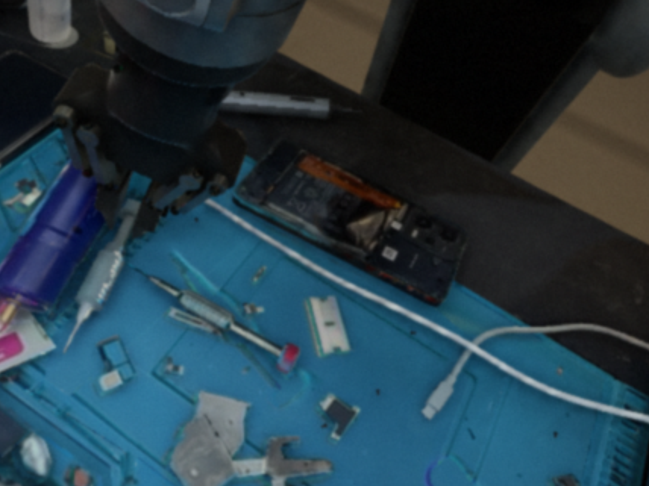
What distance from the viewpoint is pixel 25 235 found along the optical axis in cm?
32.0

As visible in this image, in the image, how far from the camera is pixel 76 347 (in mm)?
325

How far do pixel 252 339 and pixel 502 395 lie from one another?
0.164m

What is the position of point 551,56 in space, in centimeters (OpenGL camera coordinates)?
(20.5, 17.0, -53.1)

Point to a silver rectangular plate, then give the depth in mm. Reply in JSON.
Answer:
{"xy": [335, 320], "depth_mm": 376}

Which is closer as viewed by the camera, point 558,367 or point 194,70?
point 194,70

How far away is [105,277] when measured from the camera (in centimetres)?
33.8

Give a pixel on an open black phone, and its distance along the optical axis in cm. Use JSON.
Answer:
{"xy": [332, 202], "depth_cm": 42.4}

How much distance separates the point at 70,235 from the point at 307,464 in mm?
190

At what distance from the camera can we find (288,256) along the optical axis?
39.8cm

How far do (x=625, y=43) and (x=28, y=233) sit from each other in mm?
481

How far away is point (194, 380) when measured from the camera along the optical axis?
33.2cm

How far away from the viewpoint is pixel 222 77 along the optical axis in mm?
196

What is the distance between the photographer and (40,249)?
0.317 m

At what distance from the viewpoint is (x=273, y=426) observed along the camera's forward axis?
1.083 ft

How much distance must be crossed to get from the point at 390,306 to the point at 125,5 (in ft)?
0.872

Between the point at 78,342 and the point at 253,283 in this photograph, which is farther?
the point at 253,283

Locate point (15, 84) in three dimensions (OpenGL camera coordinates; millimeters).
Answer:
(-237, 122, -410)

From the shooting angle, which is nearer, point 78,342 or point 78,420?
point 78,420
